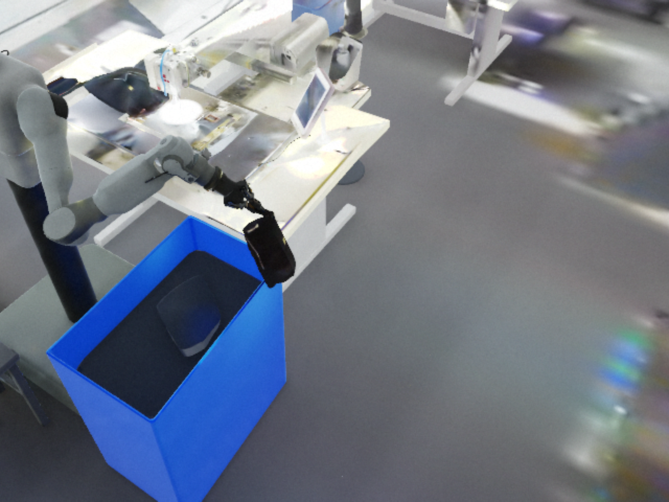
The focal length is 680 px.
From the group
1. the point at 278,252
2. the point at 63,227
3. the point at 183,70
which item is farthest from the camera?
the point at 183,70

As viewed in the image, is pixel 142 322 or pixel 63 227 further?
pixel 142 322

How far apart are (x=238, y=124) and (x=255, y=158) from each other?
8.58 inches

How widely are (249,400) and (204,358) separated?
0.558 metres

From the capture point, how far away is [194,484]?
7.696ft

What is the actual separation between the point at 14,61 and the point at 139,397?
1046 mm

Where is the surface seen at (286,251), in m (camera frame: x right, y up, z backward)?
(-0.146, -0.002, -2.085)

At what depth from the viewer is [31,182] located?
6.869ft

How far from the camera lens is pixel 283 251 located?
206.4 centimetres

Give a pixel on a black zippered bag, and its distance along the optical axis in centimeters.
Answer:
(263, 232), 198.6 centimeters

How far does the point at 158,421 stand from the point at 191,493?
1.926ft

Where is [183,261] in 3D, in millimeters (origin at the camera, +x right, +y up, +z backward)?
(-541, -39, -2428)

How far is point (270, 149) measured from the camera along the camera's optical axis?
103.71 inches

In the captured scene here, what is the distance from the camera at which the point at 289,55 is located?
2.967 metres

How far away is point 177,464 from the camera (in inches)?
83.88

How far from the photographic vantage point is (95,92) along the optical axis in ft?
9.339

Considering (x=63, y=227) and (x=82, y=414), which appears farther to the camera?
(x=82, y=414)

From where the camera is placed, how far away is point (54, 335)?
2634 millimetres

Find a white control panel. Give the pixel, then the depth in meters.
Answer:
[315, 99], 2.513 meters
